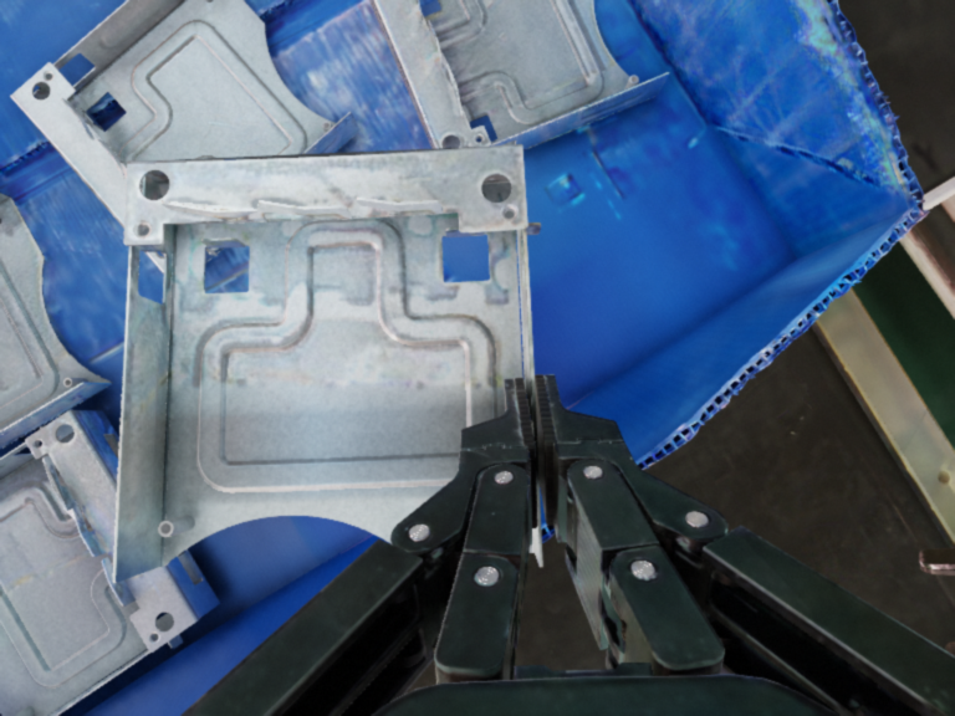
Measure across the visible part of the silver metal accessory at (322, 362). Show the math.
True size: about 11.4 cm
Endpoints: (123, 370), (533, 355)
Size in pixels = sqrt((533 - 123)^2 + (370 - 355)^2) = 410 px
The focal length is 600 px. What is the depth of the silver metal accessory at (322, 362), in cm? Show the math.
Depth = focal length * true size / size in pixels = 600 * 11.4 / 410 = 16.7 cm
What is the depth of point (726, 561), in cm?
9.3
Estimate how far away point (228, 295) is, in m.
0.183
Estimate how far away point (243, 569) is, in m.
0.287
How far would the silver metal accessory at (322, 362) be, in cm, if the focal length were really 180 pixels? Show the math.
Depth = focal length * true size / size in pixels = 180 * 11.4 / 410 = 5.0 cm
